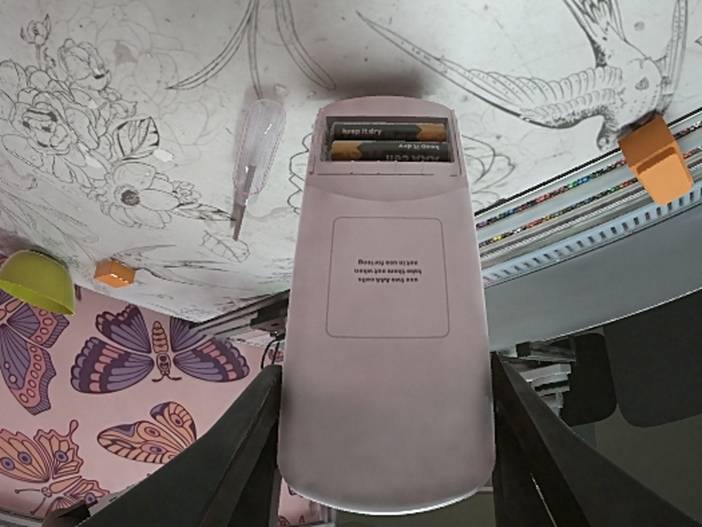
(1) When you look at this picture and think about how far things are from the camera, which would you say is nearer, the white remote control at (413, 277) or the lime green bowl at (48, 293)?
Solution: The white remote control
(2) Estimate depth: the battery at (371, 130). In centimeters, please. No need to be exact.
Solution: About 14 cm
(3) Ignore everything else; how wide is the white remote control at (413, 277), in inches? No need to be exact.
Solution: About 2 in
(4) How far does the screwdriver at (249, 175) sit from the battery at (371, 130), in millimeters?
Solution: About 74 mm
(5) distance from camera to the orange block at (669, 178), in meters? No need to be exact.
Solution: About 0.17 m
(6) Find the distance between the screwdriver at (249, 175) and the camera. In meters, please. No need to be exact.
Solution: About 0.18 m
